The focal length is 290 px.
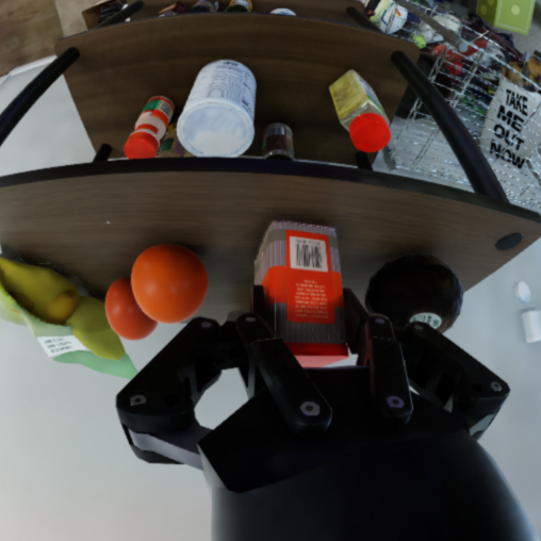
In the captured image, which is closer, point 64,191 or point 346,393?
point 346,393

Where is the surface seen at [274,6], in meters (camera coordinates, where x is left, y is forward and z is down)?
(-0.018, 0.509, -0.651)

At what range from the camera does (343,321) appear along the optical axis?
0.152 m

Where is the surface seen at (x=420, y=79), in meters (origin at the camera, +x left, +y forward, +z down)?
(-0.199, 0.290, -0.252)

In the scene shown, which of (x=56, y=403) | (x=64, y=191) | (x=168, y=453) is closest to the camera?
(x=168, y=453)

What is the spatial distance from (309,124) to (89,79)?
0.409m

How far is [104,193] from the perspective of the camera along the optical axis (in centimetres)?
15.2

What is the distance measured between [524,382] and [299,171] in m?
0.828

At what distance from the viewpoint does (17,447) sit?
35.0cm

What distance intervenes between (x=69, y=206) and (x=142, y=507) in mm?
512

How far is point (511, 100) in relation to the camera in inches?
25.39

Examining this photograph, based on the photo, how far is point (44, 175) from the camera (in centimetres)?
13.6

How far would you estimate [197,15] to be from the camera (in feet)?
0.966

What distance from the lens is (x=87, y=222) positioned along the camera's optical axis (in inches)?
6.95

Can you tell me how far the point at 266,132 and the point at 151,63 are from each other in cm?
23.8

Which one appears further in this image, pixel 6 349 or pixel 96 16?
pixel 96 16

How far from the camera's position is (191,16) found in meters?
0.295
